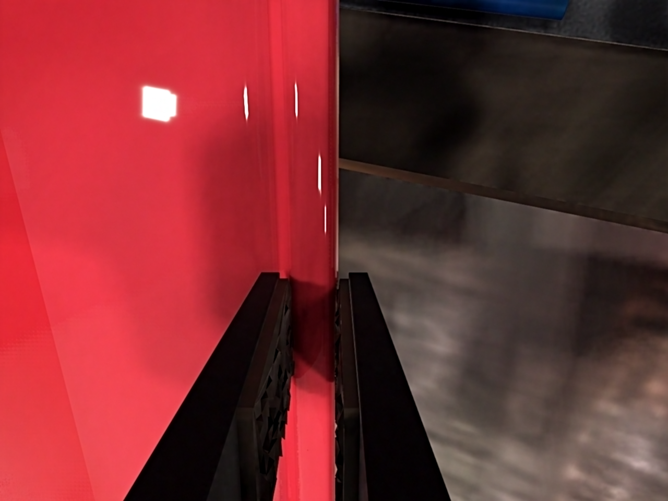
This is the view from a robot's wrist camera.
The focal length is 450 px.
Looking through the camera, the surface at (x=167, y=226) is about 12 centimetres away.
Of the two, the surface at (x=264, y=376) and the surface at (x=134, y=462), the farther is the surface at (x=134, y=462).
From where the picture was taken, the surface at (x=101, y=360) is about 15 centimetres away.
The distance from the camera to the surface at (x=329, y=415) is 10 centimetres.
Along the camera's viewing axis, the surface at (x=193, y=300) is 13 centimetres out.
The distance between the lens and the surface at (x=350, y=74) is 33 centimetres.
